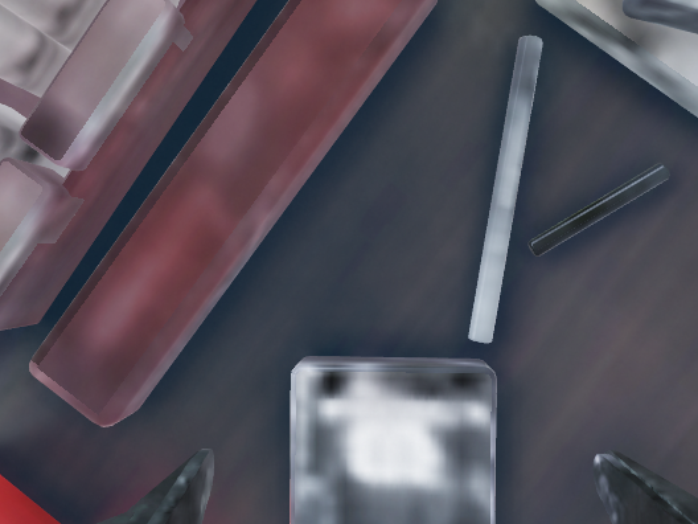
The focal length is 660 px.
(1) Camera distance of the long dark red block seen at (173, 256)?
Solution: approx. 0.166 meters
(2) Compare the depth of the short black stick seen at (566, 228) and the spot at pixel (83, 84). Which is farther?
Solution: the short black stick seen at (566, 228)
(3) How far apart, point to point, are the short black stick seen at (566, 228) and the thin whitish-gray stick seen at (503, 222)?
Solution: approx. 0.017 meters
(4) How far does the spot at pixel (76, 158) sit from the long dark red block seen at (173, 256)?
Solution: approx. 0.032 meters
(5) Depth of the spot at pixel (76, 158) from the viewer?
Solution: approx. 0.154 meters
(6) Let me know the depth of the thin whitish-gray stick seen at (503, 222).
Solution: approx. 0.179 meters
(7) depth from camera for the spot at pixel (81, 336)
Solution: approx. 0.168 meters
